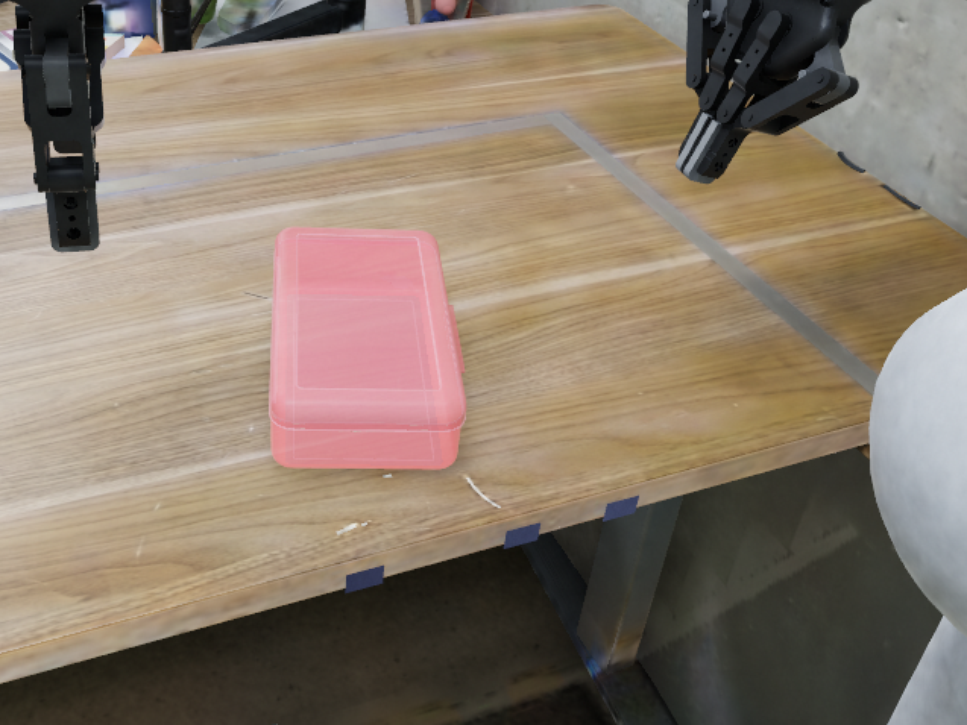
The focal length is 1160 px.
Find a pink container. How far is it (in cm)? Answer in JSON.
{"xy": [340, 287], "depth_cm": 79.6}
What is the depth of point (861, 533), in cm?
118.5
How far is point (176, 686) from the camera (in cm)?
161.3
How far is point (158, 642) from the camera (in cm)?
167.1
